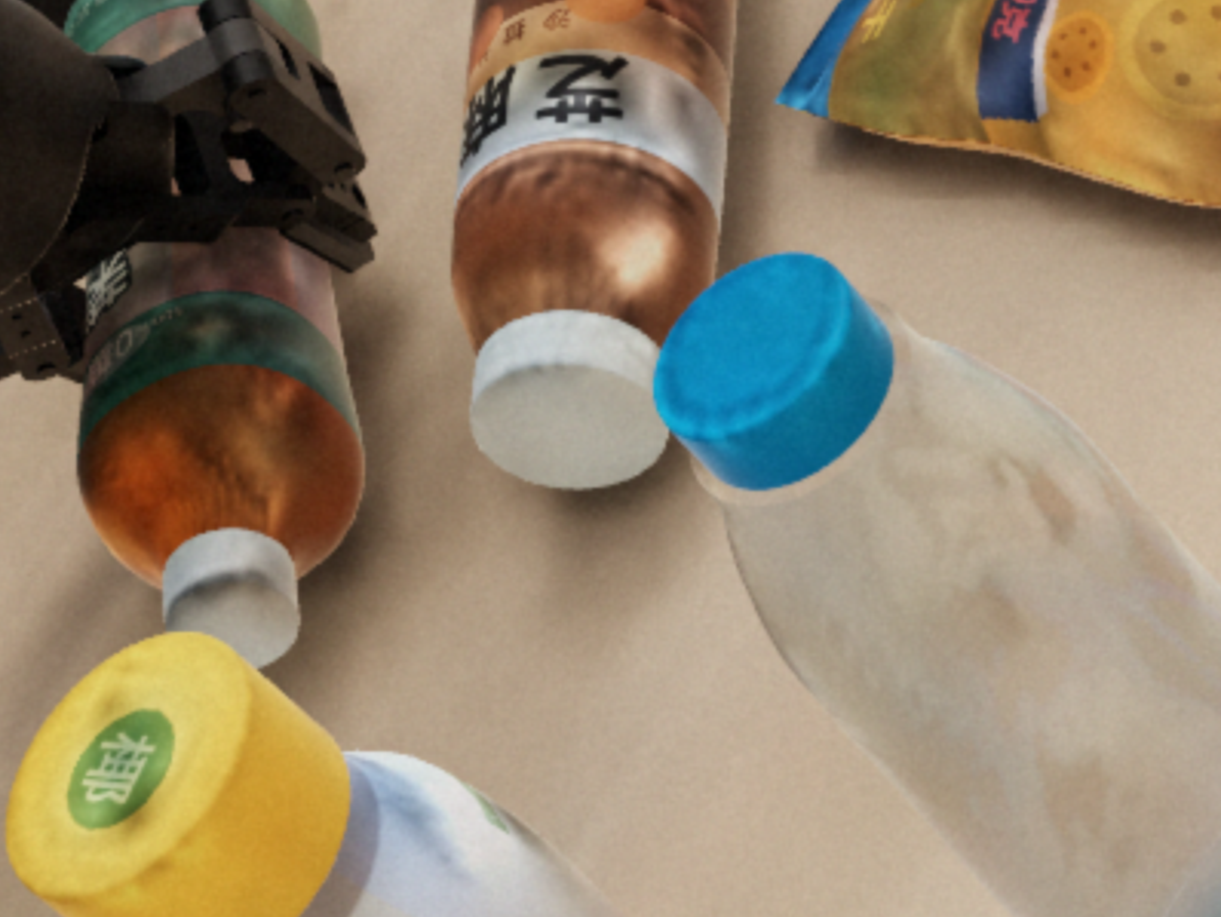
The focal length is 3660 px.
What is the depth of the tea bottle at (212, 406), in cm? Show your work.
True size ≈ 6.2 cm
Edge pixels: (79, 415), (352, 397)
Apparent size = √((352 − 79)² + (415 − 397)²) = 274 px
Distance = focal length × true size ÷ apparent size = 3660 × 6.2 ÷ 274 = 82.8 cm
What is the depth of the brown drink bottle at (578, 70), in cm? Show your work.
True size ≈ 5.9 cm
Edge pixels: (469, 62), (729, 82)
Apparent size = √((729 − 469)² + (82 − 62)²) = 261 px
Distance = focal length × true size ÷ apparent size = 3660 × 5.9 ÷ 261 = 82.7 cm
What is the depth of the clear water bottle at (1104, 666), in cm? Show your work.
True size ≈ 5.8 cm
Edge pixels: (929, 826), (1208, 573)
Apparent size = √((1208 − 929)² + (826 − 573)²) = 377 px
Distance = focal length × true size ÷ apparent size = 3660 × 5.8 ÷ 377 = 56.3 cm
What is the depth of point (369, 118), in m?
0.95
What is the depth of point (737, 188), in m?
0.84
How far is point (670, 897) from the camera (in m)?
0.72
